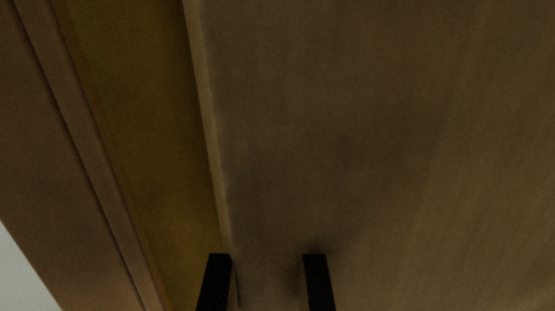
Input: How far ahead of the fingertips, along the approach axis, is the surface at <142, 164> (cm)? Answer in JSON.
Output: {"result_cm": 1.9}
Input: In gripper-forward terms, how far away is the surface at <378, 189> from the tips (cm)? Answer in JSON.
Output: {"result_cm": 0.9}
Input: Please estimate how far the surface at <545, 105> lies ahead of the gripper tips along its pointing axis. Use cm. Answer in JSON.
Output: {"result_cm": 3.1}
Input: Identify whether the surface at <545, 105> is left or right of the gripper in the image. Answer in JSON.
Output: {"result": "right"}
Input: is it lined up with the surface at <378, 189> within 5 cm or not
Answer in JSON.
Output: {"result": true}
